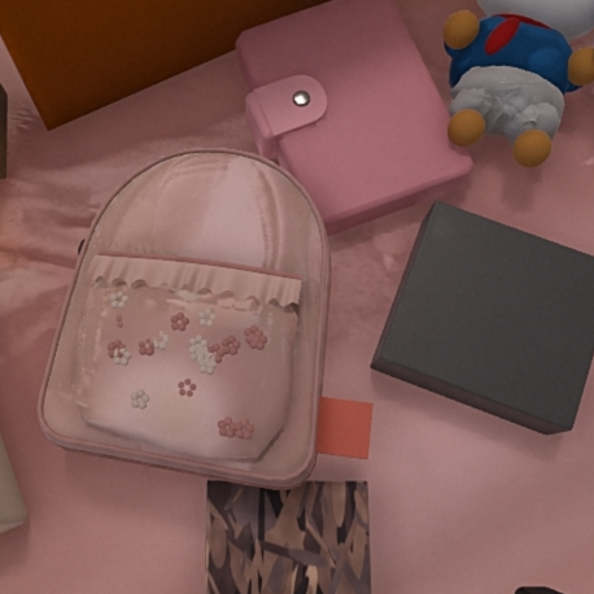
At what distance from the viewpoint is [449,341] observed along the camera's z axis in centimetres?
23.9

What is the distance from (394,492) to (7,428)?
147mm

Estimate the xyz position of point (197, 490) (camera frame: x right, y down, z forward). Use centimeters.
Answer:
(-3.7, 7.2, 23.9)

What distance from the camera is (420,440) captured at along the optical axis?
0.250m

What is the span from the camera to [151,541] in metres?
0.233

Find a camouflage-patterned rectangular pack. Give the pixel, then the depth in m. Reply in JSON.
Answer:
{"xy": [284, 566], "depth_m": 0.213}

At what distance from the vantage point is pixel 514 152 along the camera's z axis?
0.864 feet

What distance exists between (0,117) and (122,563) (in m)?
0.182

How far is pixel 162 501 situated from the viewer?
0.237m

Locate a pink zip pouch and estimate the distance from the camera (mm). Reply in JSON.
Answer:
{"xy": [218, 270], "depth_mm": 208}

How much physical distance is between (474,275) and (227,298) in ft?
0.313

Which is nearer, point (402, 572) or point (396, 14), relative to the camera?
point (402, 572)

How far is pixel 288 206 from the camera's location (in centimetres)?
22.6

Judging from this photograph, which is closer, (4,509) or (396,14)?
(4,509)

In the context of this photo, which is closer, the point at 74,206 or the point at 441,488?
the point at 441,488

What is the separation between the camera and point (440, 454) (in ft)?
0.816

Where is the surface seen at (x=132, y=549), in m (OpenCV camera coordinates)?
(-0.059, 0.091, 0.231)

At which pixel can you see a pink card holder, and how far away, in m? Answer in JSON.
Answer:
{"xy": [341, 108], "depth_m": 0.269}

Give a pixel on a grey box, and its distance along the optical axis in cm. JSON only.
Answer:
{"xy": [480, 315], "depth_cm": 24.3}

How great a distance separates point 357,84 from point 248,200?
8.1 centimetres

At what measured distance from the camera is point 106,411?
7.68 inches
